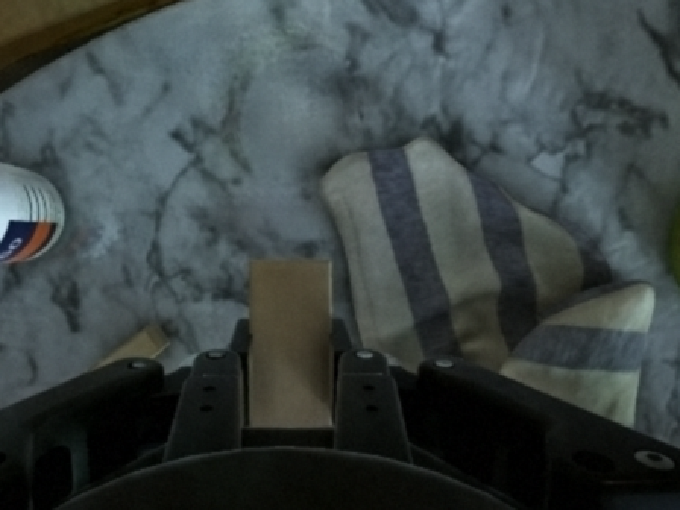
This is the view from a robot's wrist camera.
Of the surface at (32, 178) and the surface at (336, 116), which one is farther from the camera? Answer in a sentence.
The surface at (336, 116) lies farther out.
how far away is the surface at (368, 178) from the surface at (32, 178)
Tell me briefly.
About 165 mm, straight-line.
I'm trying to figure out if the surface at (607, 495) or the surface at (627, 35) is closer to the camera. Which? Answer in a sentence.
It looks like the surface at (607, 495) is nearer.
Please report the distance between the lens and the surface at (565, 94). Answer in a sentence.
It's 295 mm away.
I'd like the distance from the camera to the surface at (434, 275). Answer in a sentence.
That's 274 mm.
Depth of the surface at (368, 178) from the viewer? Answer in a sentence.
The surface at (368, 178) sits about 269 mm away.
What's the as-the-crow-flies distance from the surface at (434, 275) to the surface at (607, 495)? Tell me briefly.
194 mm or so.
